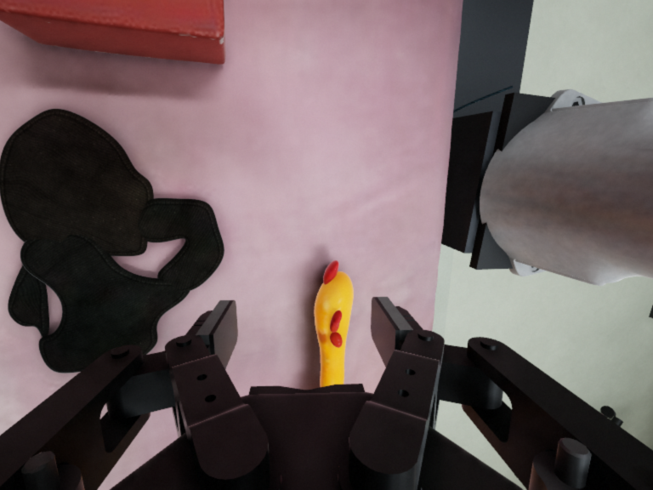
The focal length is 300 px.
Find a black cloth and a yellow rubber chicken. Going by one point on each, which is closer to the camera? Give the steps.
Black cloth: at (49, 188), depth ≈ 21.1 cm
Yellow rubber chicken: at (330, 330), depth ≈ 25.3 cm
Compare the depths: 21.1 < 25.3
Answer: black cloth
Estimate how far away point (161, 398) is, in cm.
9.9
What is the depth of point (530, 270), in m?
0.332
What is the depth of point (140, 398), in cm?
9.6
